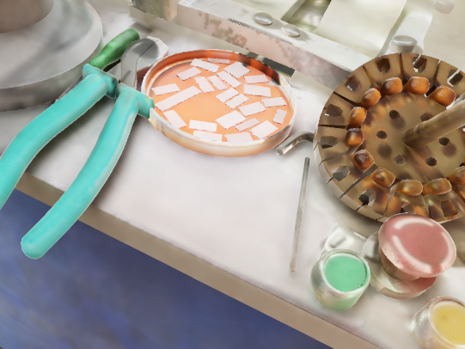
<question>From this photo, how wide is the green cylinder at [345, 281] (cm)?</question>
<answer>2.7 cm</answer>
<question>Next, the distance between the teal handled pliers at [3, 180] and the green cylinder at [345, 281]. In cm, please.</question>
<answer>18.2 cm</answer>
